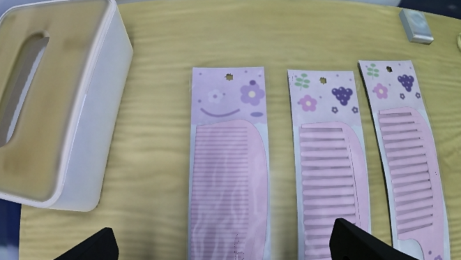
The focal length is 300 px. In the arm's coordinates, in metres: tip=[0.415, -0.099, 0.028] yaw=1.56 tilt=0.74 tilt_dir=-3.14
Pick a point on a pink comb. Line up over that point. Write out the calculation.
Pink comb: at (414, 186)
Going straight down, the gripper lands at: (227, 234)
Gap right in the picture ~ 0.150 m
Gap up in the picture ~ 0.025 m
Picture right, in the arm's axes = (cos(yaw), sin(yaw)) = (cos(1.56), sin(1.56)) = (0.011, 1.000)
Picture up, in the arm's axes = (-sin(yaw), cos(yaw)) = (-1.000, 0.011)
Move = gap right * picture right + gap up * picture up = 0.150 * (0.011, 1.000) + 0.025 * (-1.000, 0.011) = (-0.023, 0.150) m
New position = tip + move = (0.415, -0.099) + (-0.023, 0.150) = (0.392, 0.051) m
Distance to move = sqrt((-0.023)**2 + 0.150**2) = 0.152 m
Lined up before moving (within 0.02 m)? 0.152 >= 0.02, so no
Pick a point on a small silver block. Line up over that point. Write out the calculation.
Small silver block: at (414, 19)
Going straight down, the gripper lands at: (227, 234)
Gap right in the picture ~ 0.197 m
Gap up in the picture ~ 0.188 m
Picture right, in the arm's axes = (cos(yaw), sin(yaw)) = (cos(1.56), sin(1.56)) = (0.011, 1.000)
Picture up, in the arm's axes = (-sin(yaw), cos(yaw)) = (-1.000, 0.011)
Move = gap right * picture right + gap up * picture up = 0.197 * (0.011, 1.000) + 0.188 * (-1.000, 0.011) = (-0.186, 0.199) m
New position = tip + move = (0.415, -0.099) + (-0.186, 0.199) = (0.229, 0.100) m
Distance to move = sqrt((-0.186)**2 + 0.199**2) = 0.272 m
Lined up before moving (within 0.02 m)? 0.272 >= 0.02, so no
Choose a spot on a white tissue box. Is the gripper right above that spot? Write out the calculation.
White tissue box: at (104, 82)
Going straight down, the gripper lands at: (227, 234)
Gap right in the picture ~ -0.084 m
Gap up in the picture ~ 0.102 m
Picture right, in the arm's axes = (cos(yaw), sin(yaw)) = (cos(1.56), sin(1.56)) = (0.011, 1.000)
Picture up, in the arm's axes = (-sin(yaw), cos(yaw)) = (-1.000, 0.011)
Move = gap right * picture right + gap up * picture up = -0.084 * (0.011, 1.000) + 0.102 * (-1.000, 0.011) = (-0.103, -0.083) m
New position = tip + move = (0.415, -0.099) + (-0.103, -0.083) = (0.312, -0.182) m
Distance to move = sqrt((-0.103)**2 + (-0.083)**2) = 0.132 m
Lined up (within 0.02 m)? 0.132 >= 0.02, so no
